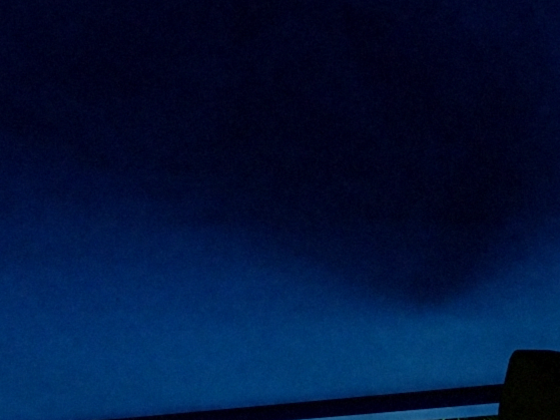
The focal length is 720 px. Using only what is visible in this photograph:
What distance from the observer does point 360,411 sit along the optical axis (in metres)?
0.136

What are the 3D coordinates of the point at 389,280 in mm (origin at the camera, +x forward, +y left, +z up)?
(95, -14, -9)

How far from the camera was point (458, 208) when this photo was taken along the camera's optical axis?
8.0 cm

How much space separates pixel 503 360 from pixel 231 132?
0.244ft

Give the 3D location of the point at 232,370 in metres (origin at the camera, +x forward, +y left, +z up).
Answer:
(0.124, 0.008, -0.028)

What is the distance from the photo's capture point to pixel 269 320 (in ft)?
0.348

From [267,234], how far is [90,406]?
76 mm

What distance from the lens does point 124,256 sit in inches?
3.49

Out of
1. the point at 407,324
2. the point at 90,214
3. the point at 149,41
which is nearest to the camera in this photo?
the point at 149,41

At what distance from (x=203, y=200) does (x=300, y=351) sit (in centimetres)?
4.7

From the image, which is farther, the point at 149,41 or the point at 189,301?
the point at 189,301

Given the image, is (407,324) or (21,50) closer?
(21,50)

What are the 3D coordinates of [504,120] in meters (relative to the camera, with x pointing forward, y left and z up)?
(0.068, -0.021, 0.008)

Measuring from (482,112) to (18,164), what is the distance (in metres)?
0.045

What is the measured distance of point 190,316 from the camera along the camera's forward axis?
10.4cm

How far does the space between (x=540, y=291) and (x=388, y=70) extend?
0.166 feet

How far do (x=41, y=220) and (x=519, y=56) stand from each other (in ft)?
0.174

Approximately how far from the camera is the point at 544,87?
0.064m

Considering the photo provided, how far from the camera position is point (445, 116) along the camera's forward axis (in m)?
0.067

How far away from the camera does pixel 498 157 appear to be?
0.072 m

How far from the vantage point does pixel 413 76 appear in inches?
2.45

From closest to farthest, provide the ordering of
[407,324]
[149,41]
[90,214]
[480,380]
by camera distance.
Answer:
[149,41], [90,214], [407,324], [480,380]

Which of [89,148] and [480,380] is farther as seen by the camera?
[480,380]
